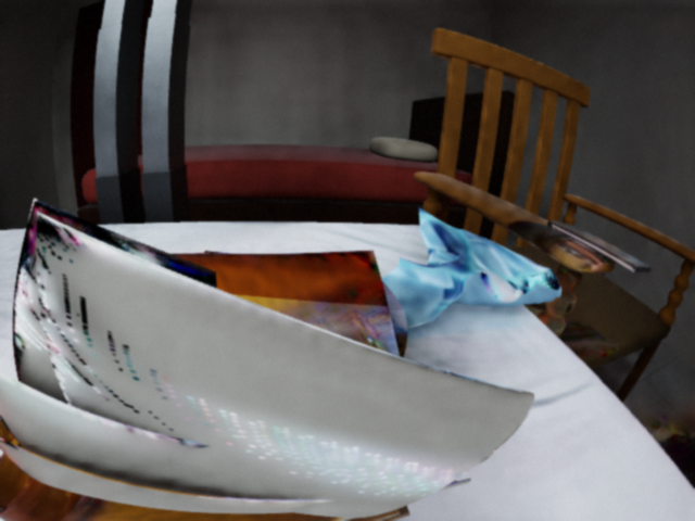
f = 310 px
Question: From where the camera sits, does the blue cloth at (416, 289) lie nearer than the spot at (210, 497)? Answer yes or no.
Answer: No

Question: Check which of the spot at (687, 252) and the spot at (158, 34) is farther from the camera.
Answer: The spot at (687, 252)

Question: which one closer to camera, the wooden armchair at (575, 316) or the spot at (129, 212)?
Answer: The spot at (129, 212)

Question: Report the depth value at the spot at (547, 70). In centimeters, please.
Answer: 69.8 cm

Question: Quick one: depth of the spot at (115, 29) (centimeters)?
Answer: 29.2 cm

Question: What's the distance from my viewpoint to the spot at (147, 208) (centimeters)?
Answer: 42.0 cm

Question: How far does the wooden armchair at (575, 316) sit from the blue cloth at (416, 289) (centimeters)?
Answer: 53.5 cm

